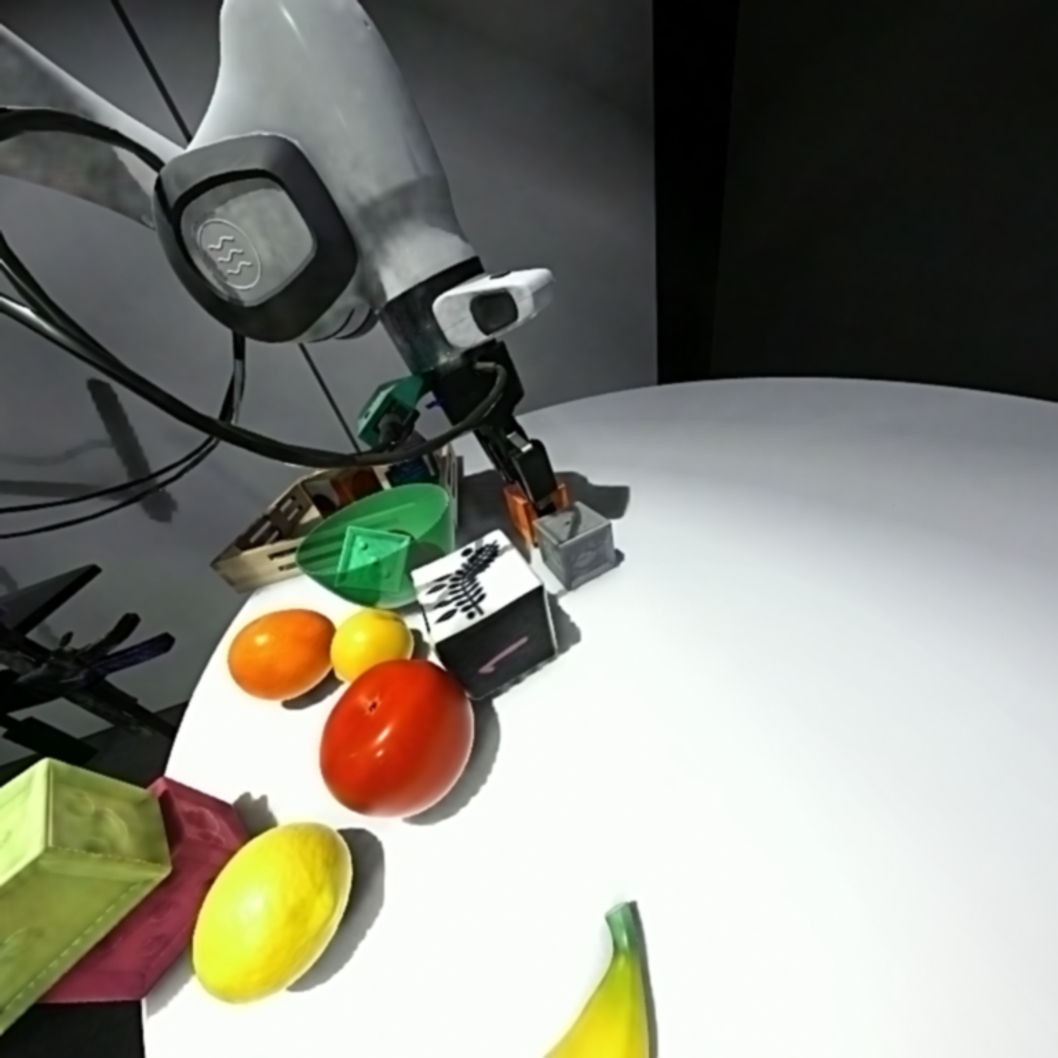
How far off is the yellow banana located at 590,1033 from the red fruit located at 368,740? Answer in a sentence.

The real-world distance between the red fruit located at 368,740 and the yellow banana located at 590,1033 is approximately 12.4 centimetres.

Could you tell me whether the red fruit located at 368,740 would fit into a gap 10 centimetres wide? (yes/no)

Yes

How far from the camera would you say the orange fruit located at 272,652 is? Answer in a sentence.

The orange fruit located at 272,652 appears at a camera distance of 23.4 centimetres.

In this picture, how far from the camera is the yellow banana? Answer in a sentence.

The depth of the yellow banana is 10.5 centimetres.

